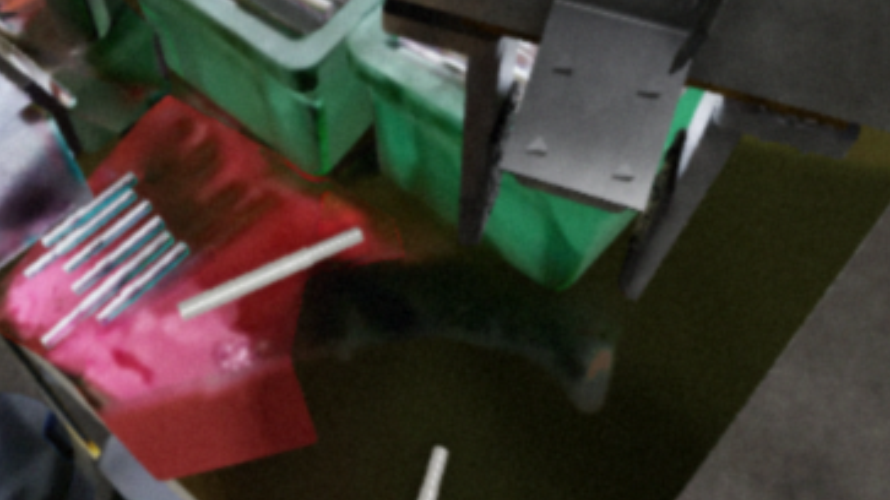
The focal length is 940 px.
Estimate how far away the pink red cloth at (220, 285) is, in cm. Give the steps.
Real span ≈ 20.8 cm
Edges: (105, 423), (312, 176)
Span in pixels = √((312 - 105)² + (423 - 176)²) = 322 px
Distance from the camera = focal length · real span / span in pixels = 940 · 20.8 / 322 = 60.7 cm
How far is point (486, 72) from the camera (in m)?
0.218
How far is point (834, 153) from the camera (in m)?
0.191
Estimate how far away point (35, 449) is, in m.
1.181
